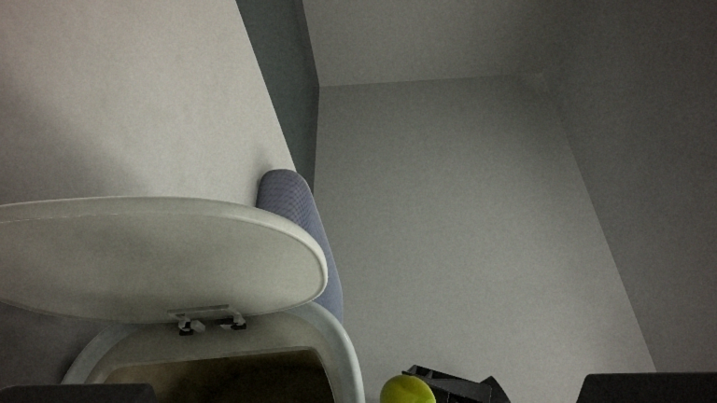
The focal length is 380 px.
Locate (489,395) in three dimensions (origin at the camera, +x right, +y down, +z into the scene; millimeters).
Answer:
(162, 240, 472)

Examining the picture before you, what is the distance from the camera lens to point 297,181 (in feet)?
1.463

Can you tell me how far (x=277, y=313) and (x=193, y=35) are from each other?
9.54 inches

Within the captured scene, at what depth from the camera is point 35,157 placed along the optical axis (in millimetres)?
158

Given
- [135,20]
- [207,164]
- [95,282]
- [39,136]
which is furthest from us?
[207,164]

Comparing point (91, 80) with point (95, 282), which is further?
point (91, 80)

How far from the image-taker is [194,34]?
0.305 metres

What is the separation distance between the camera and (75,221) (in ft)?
0.299

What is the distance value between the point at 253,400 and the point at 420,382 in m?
0.226

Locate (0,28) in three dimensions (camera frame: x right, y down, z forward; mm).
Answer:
(-137, -66, 146)

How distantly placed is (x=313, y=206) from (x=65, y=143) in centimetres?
31.1

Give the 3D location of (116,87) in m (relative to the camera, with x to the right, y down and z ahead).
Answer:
(-0.133, -0.063, 0.210)

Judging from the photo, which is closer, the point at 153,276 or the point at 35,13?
the point at 153,276

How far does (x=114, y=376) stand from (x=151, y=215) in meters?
0.140

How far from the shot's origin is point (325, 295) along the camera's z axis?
1.749ft

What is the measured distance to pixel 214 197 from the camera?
0.328 metres

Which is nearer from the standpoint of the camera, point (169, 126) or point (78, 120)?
point (78, 120)

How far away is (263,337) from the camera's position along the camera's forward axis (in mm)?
172

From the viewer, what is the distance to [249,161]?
42.4 centimetres

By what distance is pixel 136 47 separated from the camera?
0.229 metres

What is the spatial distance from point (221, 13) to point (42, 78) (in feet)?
0.777

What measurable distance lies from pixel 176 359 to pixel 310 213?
289mm

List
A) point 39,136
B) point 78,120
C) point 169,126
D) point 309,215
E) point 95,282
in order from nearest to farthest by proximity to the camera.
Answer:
point 95,282 < point 39,136 < point 78,120 < point 169,126 < point 309,215
